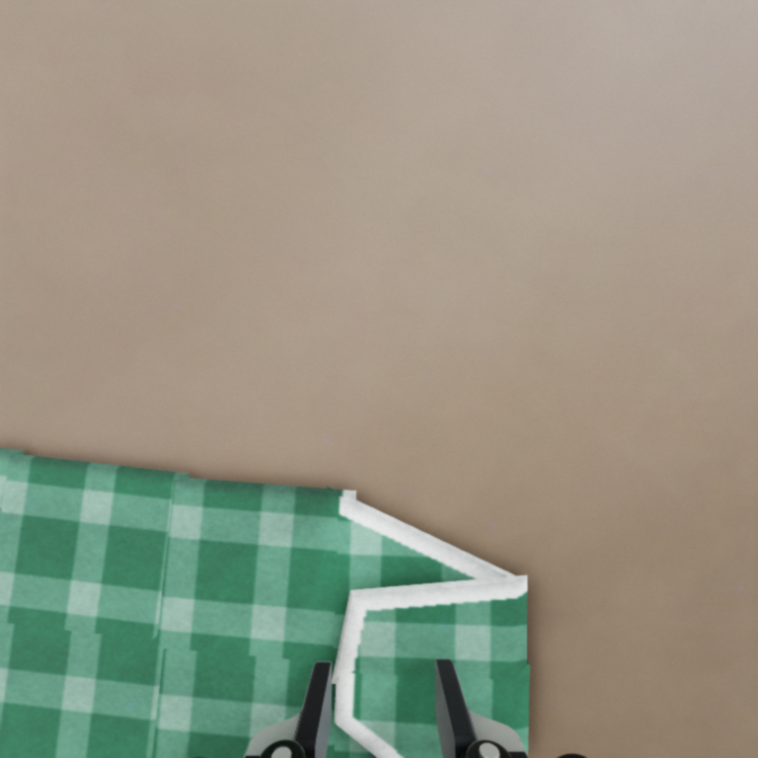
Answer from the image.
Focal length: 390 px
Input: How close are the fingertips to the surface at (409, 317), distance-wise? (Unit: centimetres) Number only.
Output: 14.6
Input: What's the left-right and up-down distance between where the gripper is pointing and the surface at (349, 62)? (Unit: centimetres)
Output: 1.6 to the left and 26.7 up
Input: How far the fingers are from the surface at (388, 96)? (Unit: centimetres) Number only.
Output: 25.0
